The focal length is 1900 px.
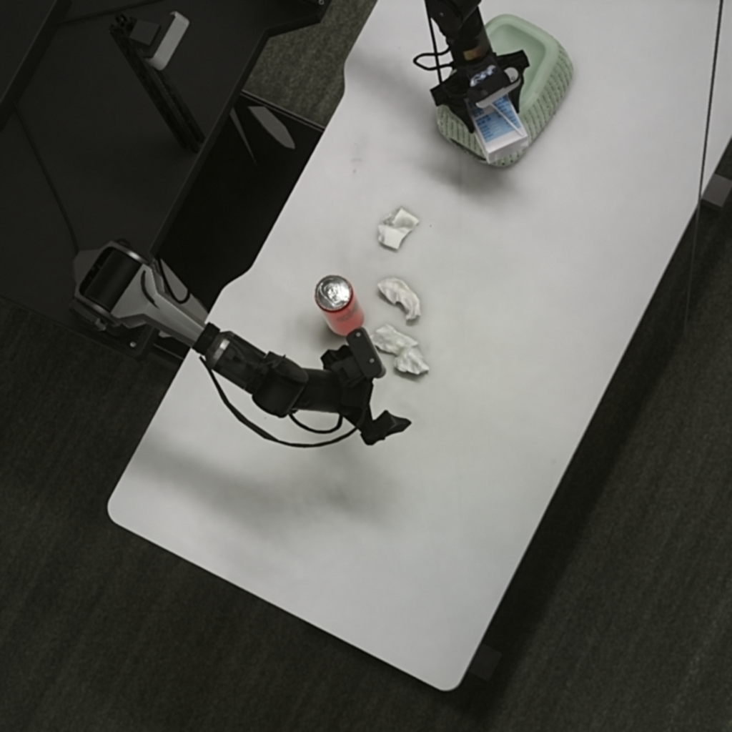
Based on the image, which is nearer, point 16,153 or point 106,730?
point 16,153

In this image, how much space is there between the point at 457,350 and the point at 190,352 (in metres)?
0.408

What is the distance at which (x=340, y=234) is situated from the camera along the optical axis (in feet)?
9.564

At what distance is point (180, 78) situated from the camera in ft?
9.804

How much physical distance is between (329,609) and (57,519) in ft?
3.343

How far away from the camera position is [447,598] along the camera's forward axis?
276.1 cm

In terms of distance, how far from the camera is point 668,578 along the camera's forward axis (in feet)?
11.390

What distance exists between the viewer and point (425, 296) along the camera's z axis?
2875 mm

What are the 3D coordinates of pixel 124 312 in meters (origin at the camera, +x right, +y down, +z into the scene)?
(-0.313, -0.070, 2.462)

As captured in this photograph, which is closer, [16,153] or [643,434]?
[16,153]

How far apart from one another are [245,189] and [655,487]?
0.951 m

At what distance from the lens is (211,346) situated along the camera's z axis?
246.2 cm

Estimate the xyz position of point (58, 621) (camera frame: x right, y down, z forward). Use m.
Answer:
(-0.581, 0.484, 3.594)

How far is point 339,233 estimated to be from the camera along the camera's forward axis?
2916 millimetres

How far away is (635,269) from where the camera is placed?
9.331ft

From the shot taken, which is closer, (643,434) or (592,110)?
(592,110)

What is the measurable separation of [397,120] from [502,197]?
0.682 feet
